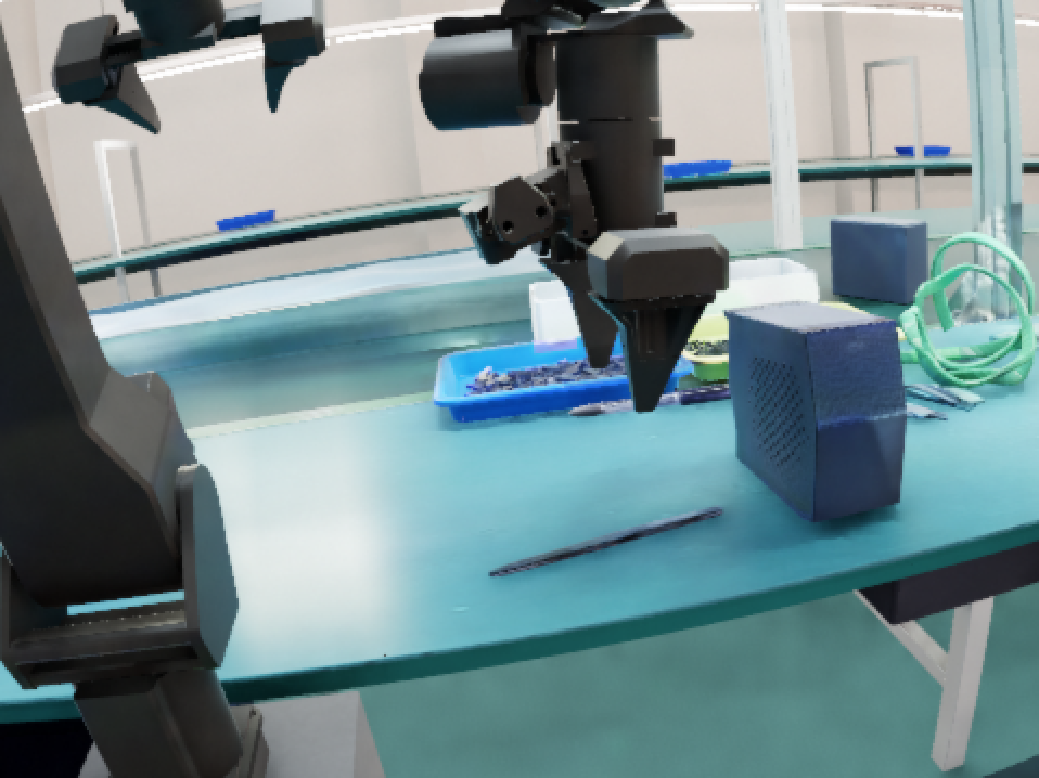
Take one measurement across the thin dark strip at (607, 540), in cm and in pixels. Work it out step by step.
Real size ~ 15.2 cm
Edge pixels: (488, 574), (722, 508)
Size in the image = sqrt((722 - 488)**2 + (574 - 508)**2) = 243 px
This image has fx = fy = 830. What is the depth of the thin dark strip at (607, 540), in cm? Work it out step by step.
Depth = focal length * real size / size in the image = 830 * 15.2 / 243 = 51.9 cm
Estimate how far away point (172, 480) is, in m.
0.27
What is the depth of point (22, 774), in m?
0.79
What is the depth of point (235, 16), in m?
0.46
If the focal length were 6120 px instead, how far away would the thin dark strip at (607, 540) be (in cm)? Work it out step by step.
Depth = focal length * real size / size in the image = 6120 * 15.2 / 243 = 382.8 cm
